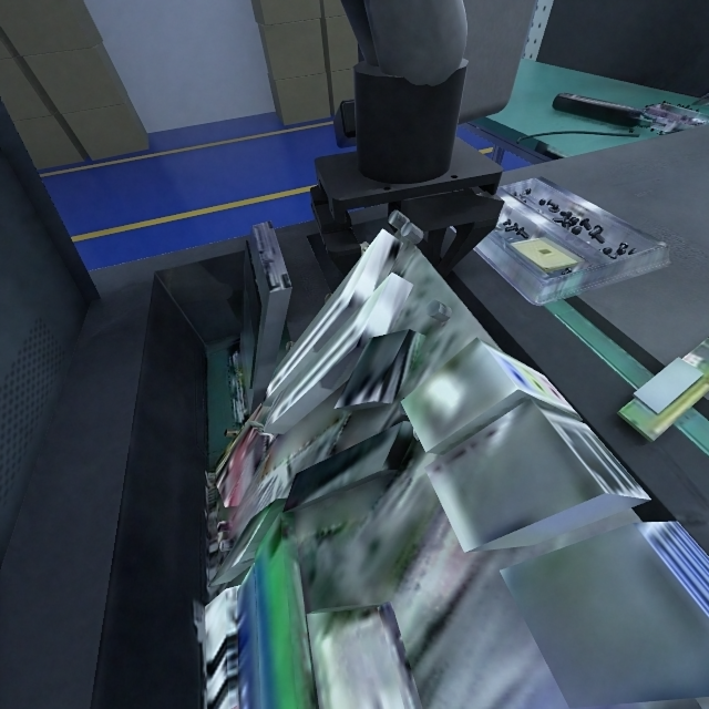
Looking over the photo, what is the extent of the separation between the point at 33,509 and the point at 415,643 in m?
0.19

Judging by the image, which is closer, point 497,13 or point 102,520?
point 102,520

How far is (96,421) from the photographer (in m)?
0.18

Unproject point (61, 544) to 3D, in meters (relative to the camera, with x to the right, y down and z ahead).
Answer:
(-0.135, 0.088, 0.140)

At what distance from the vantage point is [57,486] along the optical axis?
15.7 cm

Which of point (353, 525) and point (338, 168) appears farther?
point (338, 168)

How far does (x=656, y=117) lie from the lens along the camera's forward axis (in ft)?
1.95

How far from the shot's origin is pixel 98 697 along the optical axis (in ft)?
0.36

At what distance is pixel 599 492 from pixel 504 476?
0.01 metres

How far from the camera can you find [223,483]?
215mm

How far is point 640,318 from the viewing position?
19.3 cm

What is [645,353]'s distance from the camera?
0.585ft

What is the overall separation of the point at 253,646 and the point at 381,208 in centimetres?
34.7

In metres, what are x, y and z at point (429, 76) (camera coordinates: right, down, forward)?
(0.033, -0.122, 0.133)

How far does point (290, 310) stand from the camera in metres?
0.23

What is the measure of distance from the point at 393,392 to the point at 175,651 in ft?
0.59

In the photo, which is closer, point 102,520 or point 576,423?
point 576,423
